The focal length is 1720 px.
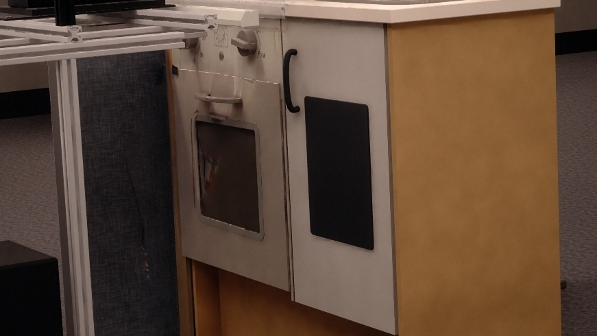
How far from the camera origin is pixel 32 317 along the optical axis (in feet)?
7.16

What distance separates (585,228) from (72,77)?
205.5 centimetres

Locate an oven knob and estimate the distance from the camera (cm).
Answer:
(249,42), 252.8 cm

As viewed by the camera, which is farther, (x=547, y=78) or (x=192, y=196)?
(x=192, y=196)

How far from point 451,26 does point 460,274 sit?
0.34 m

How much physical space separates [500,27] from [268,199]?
45.6cm

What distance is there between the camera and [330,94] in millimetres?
2383

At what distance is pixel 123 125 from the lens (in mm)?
2861

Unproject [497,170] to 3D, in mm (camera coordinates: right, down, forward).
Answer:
(273, 3, 2356)

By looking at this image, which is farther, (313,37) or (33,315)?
(313,37)

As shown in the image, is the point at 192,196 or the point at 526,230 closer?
the point at 526,230

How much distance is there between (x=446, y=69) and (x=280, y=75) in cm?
29.8

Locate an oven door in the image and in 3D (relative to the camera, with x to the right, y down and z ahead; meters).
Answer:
[221, 160], at (-0.120, -0.011, 2.674)

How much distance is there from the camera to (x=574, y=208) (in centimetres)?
421.1

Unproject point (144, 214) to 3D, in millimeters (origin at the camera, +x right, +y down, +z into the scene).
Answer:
(-260, 78, 2899)

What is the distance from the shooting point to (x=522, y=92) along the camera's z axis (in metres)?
2.36

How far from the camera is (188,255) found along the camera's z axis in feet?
9.20

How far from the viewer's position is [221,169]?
2675 mm

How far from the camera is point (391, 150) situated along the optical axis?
228.1cm
